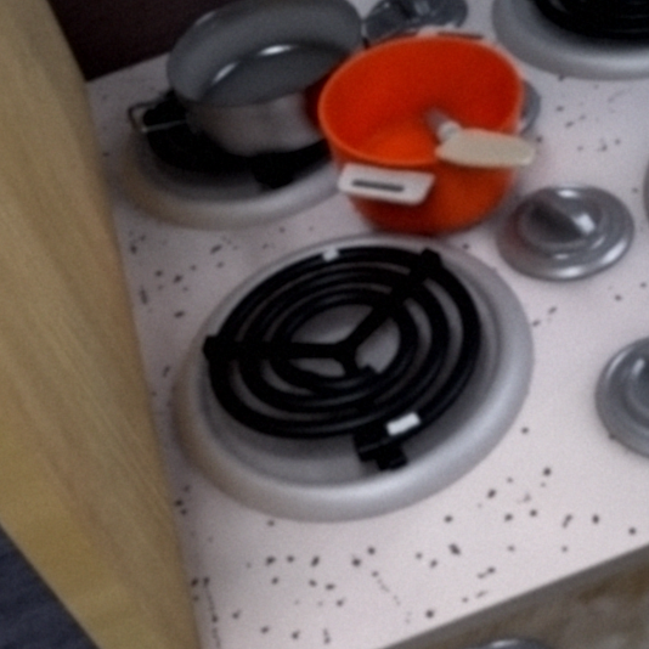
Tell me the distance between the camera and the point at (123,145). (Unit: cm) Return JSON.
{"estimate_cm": 57.5}

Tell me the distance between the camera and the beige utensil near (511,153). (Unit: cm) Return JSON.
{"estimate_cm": 38.2}

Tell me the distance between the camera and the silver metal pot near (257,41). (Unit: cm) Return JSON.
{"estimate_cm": 56.1}

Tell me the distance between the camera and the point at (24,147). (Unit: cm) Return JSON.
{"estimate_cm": 38.1}

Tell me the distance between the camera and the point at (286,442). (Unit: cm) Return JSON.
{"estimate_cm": 41.4}

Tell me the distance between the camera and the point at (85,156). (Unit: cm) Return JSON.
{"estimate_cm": 51.9}

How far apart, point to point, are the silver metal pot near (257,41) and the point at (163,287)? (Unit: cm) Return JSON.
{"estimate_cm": 14.8}

